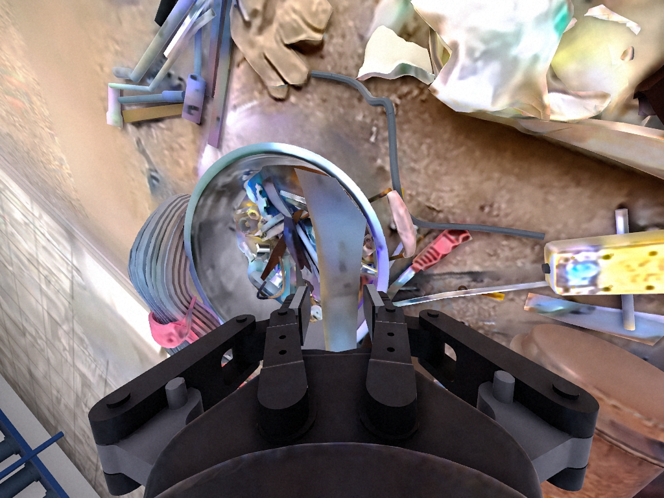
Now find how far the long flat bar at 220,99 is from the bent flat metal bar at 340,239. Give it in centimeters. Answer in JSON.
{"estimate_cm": 45.8}
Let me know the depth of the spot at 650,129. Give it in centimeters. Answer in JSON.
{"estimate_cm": 18.0}
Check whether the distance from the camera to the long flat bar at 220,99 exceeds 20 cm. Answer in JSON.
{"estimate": true}
